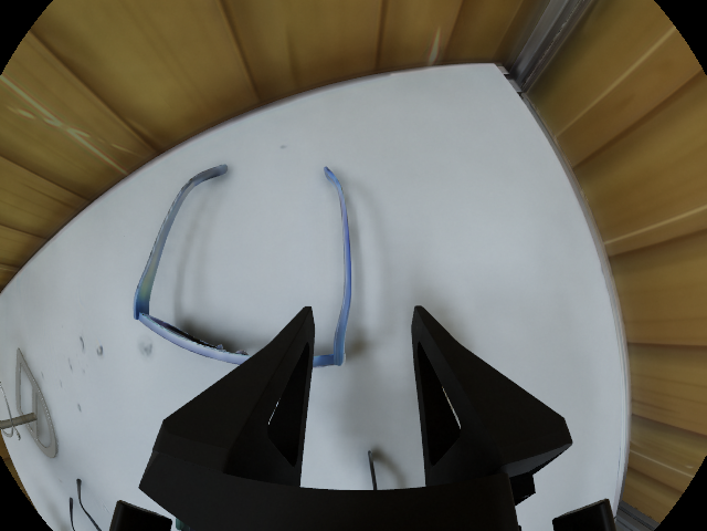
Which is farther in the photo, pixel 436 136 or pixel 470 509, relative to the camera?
pixel 436 136

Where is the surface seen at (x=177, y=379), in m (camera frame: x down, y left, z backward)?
(0.092, 0.142, -0.178)

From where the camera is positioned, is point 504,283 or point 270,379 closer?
point 270,379

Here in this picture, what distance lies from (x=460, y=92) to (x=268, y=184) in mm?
195

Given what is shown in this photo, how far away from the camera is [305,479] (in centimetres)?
16.6

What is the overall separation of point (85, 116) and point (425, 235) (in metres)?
0.294

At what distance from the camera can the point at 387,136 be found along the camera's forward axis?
0.672 feet

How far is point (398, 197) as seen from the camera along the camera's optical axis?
19.7cm

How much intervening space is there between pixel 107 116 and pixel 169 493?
26.0 cm

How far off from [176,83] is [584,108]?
1.327 ft

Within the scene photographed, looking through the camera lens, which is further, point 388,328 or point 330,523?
point 388,328

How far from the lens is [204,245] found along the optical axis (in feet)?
0.635

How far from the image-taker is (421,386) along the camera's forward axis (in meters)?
0.095

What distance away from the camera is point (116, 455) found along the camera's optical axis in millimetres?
163

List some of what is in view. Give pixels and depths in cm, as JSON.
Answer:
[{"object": "blue framed sunglasses", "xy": [203, 350], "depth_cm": 14.0}]

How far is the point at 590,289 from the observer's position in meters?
0.184

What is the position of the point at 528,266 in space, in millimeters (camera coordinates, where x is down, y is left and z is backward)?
(0, -138, -188)

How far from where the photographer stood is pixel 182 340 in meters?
0.141
